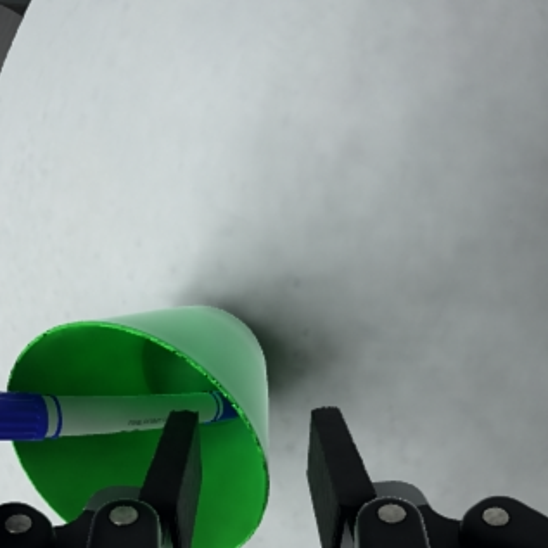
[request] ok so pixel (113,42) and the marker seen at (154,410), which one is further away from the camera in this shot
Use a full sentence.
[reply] Of pixel (113,42) and the marker seen at (154,410), the one farther from the camera is pixel (113,42).
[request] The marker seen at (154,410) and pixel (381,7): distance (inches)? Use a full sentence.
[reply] distance from the marker seen at (154,410) to pixel (381,7) is roughly 6.9 in
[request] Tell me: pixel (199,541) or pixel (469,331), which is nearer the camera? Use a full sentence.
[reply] In the comparison between pixel (199,541) and pixel (469,331), the closer to the camera is pixel (199,541).
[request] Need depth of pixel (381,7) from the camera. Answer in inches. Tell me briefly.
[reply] Pixel (381,7) has a depth from the camera of 5.4 in.
